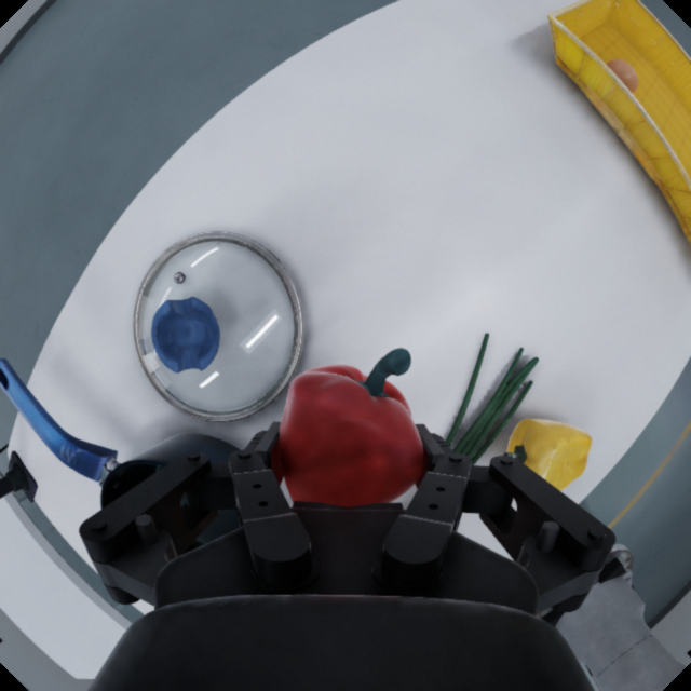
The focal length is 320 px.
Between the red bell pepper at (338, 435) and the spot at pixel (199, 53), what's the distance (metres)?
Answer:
Around 1.652 m
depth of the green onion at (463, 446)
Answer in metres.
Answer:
Around 0.268 m
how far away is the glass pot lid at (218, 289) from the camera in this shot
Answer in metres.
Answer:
Around 0.249 m
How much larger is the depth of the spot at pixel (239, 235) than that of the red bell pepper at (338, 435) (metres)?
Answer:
Around 0.145 m
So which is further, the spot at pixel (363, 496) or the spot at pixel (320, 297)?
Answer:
The spot at pixel (320, 297)
